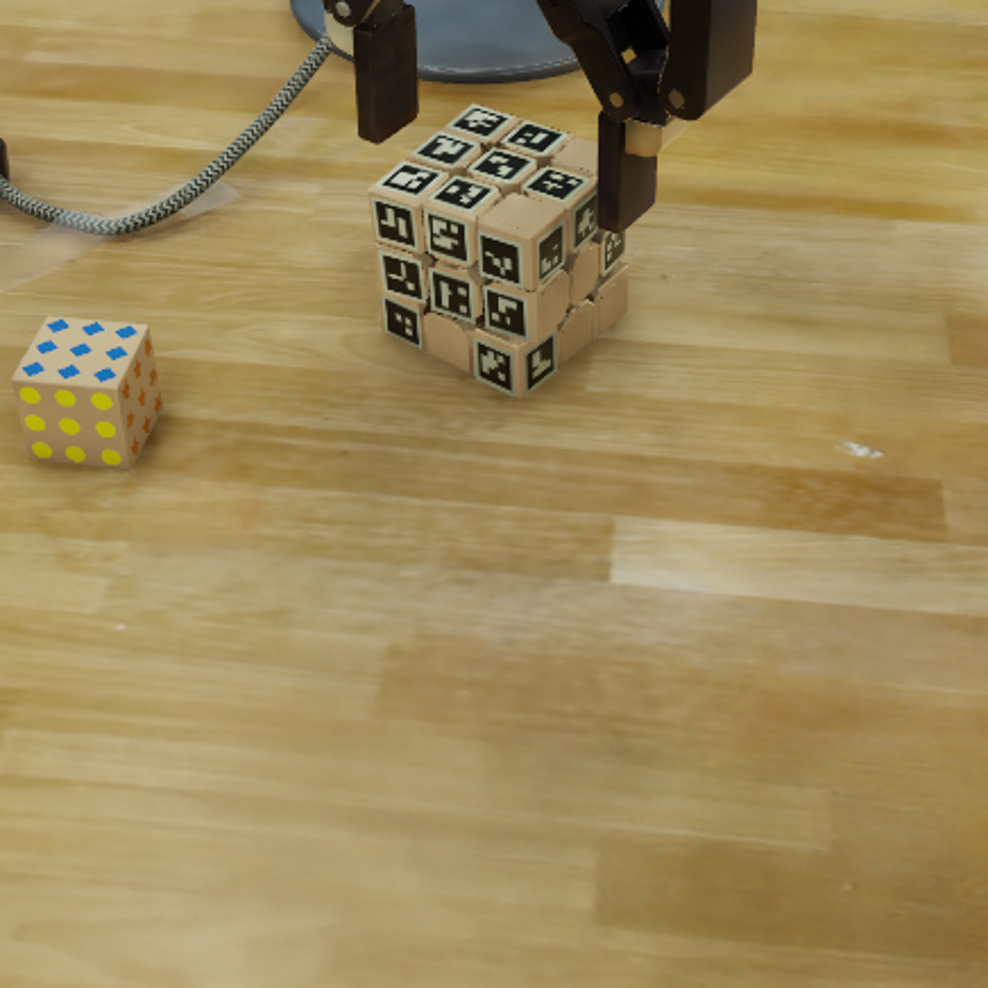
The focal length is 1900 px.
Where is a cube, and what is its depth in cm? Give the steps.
Pixel: (504, 307)
Endpoints: (416, 149), (582, 346)
Size in pixels = sqrt((582 - 416)^2 + (346 - 149)^2) = 258 px
Actual size ≈ 7.6 cm
Distance from the camera = focal length * actual size / size in pixels = 1900 * 7.6 / 258 = 56.0 cm
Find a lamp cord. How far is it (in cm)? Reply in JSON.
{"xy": [227, 157], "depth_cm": 63.1}
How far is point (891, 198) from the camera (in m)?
0.652
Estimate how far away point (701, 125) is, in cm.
68.6
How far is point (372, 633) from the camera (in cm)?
48.6
